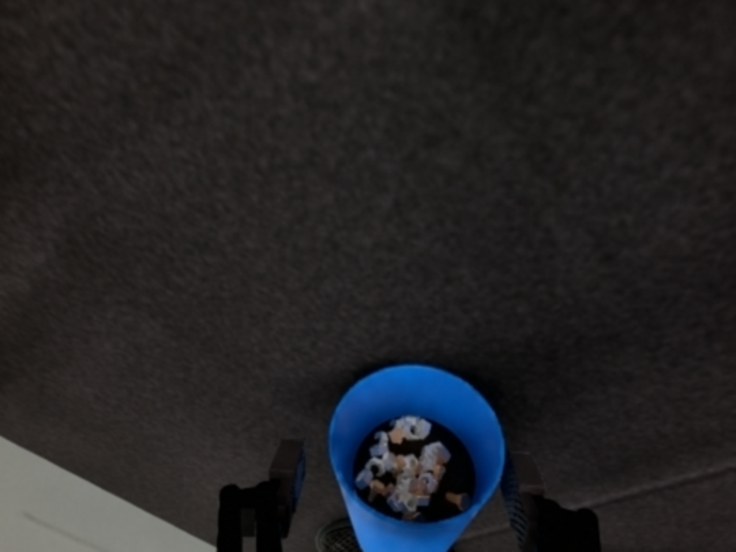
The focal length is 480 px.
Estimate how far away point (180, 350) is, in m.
0.206
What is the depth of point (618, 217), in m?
0.137
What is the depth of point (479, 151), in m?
0.131
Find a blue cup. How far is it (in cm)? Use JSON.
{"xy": [432, 398], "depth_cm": 19.6}
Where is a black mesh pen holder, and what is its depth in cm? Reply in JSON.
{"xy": [344, 525], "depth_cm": 27.6}
